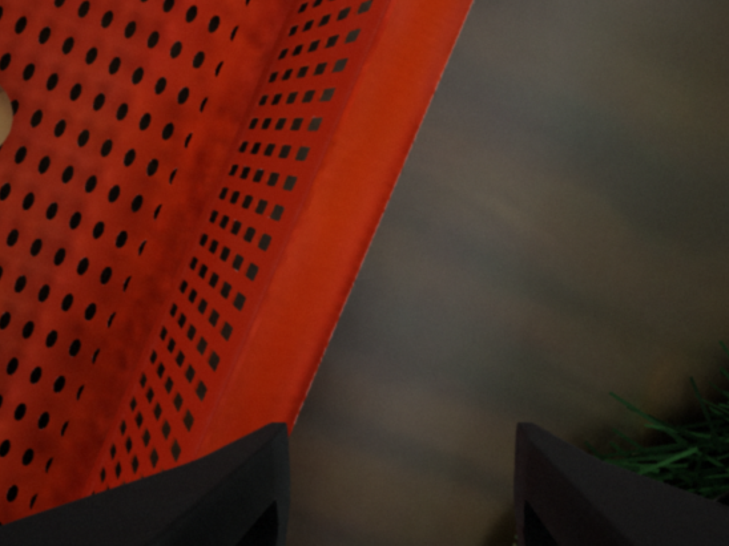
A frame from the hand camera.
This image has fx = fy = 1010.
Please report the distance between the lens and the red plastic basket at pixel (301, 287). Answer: Approximately 21 cm.
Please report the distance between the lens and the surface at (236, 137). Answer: Approximately 29 cm.
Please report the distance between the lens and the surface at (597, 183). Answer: Approximately 32 cm.
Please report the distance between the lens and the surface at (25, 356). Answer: Approximately 29 cm.
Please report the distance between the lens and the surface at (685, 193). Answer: Approximately 32 cm.
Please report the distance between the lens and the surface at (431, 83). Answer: Approximately 21 cm.
